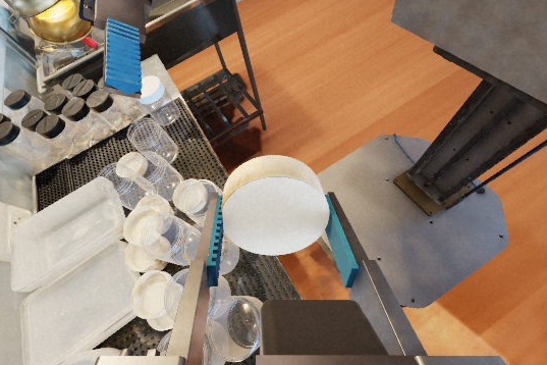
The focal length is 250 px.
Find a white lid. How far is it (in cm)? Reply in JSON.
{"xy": [280, 196], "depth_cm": 12.9}
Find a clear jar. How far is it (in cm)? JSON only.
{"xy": [160, 230], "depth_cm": 39.2}
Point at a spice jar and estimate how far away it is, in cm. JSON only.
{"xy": [91, 123], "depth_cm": 57.3}
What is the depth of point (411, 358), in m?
0.042
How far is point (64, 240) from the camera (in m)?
0.454
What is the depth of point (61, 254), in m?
0.440
